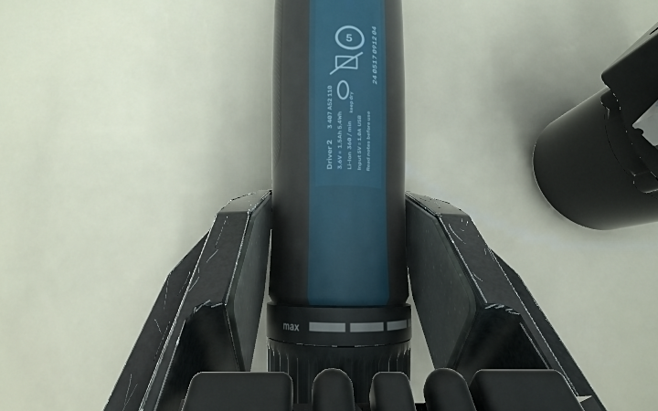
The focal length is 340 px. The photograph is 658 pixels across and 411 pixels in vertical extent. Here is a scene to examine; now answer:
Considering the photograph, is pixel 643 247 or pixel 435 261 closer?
pixel 435 261

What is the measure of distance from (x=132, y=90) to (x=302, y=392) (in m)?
0.127

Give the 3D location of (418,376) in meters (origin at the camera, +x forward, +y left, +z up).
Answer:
(0.119, -0.030, -0.059)

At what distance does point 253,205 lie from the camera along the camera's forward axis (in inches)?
3.26

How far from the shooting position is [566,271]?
0.132 metres

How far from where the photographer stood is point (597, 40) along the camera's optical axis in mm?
157

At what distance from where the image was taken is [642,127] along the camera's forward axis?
78mm

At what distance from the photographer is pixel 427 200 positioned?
9.3 centimetres

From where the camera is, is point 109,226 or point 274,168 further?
point 109,226

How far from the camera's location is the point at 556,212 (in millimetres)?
137

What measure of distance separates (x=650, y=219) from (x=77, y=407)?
194 millimetres

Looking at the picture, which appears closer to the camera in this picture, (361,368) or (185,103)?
(361,368)

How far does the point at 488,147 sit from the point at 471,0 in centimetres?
7.2

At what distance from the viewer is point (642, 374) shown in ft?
0.411

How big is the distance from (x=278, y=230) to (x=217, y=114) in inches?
2.81

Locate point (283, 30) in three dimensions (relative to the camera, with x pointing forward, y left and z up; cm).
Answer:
(9.6, 1.3, 4.9)

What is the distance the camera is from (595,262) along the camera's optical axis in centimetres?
13.3

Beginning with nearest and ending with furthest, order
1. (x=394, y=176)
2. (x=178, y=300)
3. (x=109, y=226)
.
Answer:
(x=178, y=300), (x=394, y=176), (x=109, y=226)

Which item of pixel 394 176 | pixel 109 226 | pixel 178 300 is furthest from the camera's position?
pixel 109 226

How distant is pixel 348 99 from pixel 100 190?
100 mm

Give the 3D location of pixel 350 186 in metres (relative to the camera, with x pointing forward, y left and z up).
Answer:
(0.081, -0.005, 0.004)

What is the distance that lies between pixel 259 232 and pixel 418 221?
4.0 centimetres

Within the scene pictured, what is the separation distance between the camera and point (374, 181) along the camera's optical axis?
0.272 feet
